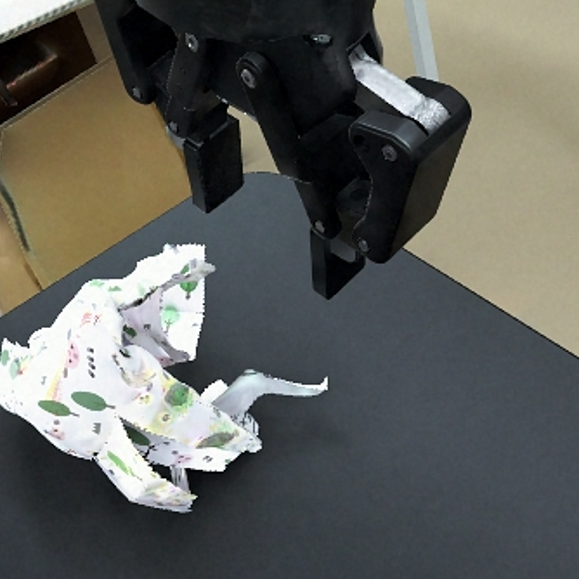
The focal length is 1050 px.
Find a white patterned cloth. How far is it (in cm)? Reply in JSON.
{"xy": [89, 352], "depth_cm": 53.1}
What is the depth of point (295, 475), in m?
0.567
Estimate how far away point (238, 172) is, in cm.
40.1
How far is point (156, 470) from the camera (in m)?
0.595
